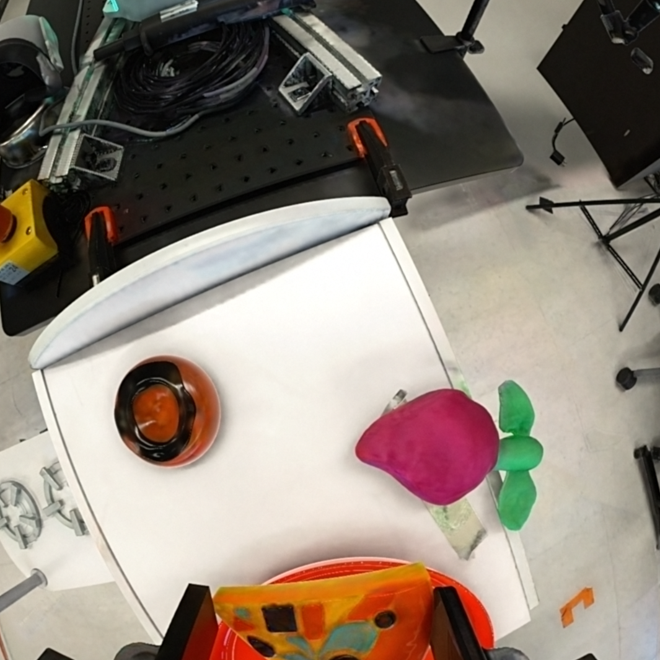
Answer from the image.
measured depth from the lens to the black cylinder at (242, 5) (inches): 11.3
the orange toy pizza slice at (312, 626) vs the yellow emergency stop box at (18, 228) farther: yellow emergency stop box
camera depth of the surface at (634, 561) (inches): 38.7
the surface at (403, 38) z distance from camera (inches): 14.7
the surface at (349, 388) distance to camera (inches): 8.3
